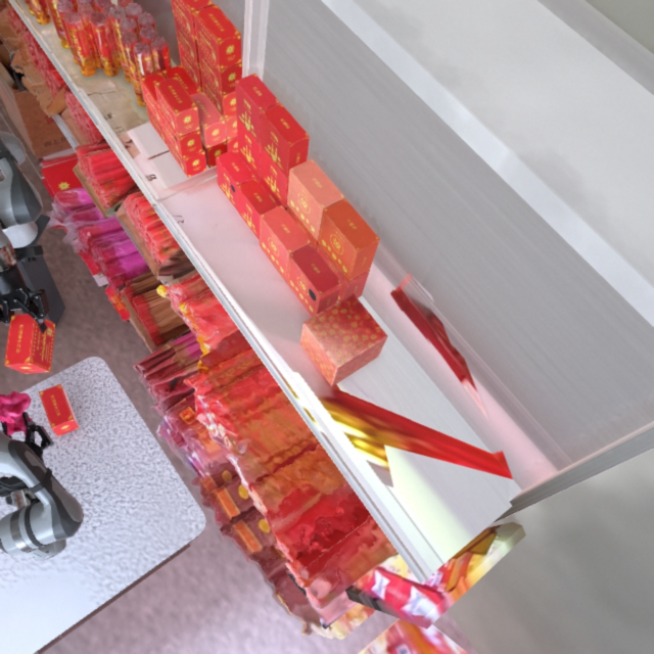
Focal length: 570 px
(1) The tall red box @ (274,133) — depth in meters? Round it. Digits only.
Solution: 1.3
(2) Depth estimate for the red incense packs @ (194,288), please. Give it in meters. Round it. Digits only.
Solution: 1.8
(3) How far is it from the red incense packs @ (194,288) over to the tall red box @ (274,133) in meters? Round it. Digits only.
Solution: 0.6
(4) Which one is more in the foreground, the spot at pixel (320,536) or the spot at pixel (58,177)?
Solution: spot at pixel (320,536)
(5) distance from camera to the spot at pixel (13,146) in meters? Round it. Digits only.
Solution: 1.7
